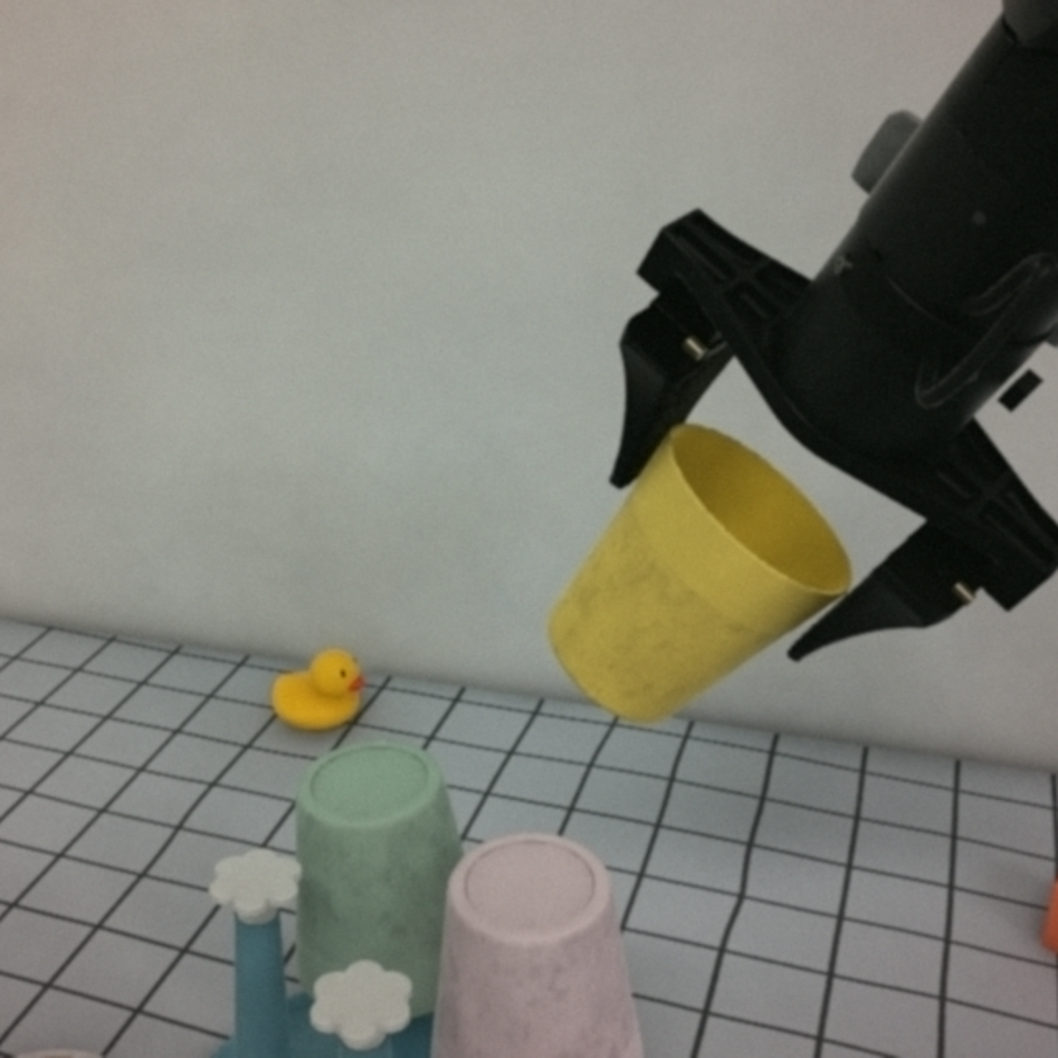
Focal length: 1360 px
How wide is the yellow cup located at (645,645), so I know how far to open the claw?
Answer:
Roughly 6.4 centimeters.
What would the yellow cup located at (645,645) measure tip to tip?
Answer:
Roughly 10.4 centimeters.
Tell me the distance between the yellow rubber duck located at (298,695) and the yellow cup located at (645,645).
Answer:
Roughly 37.8 centimeters.
Which has the larger depth value, the yellow cup located at (645,645) or the yellow rubber duck?
Answer:
The yellow rubber duck.
